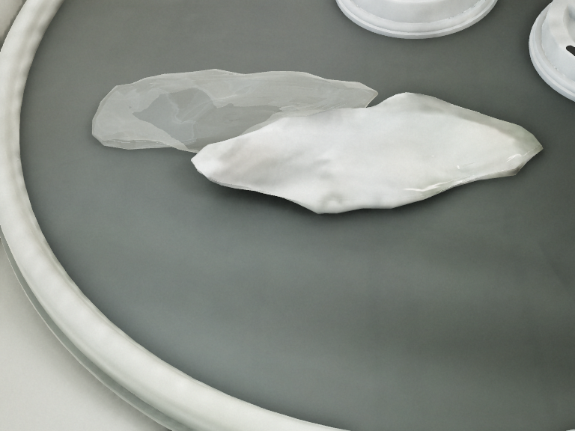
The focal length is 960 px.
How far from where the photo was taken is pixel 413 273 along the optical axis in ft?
1.34

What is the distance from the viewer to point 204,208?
0.44 meters

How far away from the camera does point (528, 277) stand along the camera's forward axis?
1.321ft

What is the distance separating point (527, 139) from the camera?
443mm

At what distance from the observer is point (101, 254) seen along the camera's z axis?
43.0 cm

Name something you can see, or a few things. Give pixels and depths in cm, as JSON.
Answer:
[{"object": "crumpled sheet", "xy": [254, 147], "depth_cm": 43.8}]

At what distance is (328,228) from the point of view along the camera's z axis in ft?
1.40

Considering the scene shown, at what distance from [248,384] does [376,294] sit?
6.7cm

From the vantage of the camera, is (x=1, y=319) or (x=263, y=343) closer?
(x=263, y=343)

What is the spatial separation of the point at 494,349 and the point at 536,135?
0.12 m

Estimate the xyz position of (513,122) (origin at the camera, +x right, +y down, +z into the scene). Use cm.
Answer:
(10.8, -4.5, 45.8)

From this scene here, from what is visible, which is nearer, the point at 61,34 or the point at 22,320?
the point at 22,320

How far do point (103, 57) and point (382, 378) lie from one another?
24.3 centimetres

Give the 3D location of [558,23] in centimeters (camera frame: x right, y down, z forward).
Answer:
(13.4, -9.5, 47.3)

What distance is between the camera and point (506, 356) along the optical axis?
38.0 centimetres

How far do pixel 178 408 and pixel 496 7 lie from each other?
0.28 meters

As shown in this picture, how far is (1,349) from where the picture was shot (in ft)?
1.41

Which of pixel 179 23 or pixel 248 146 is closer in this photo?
pixel 248 146
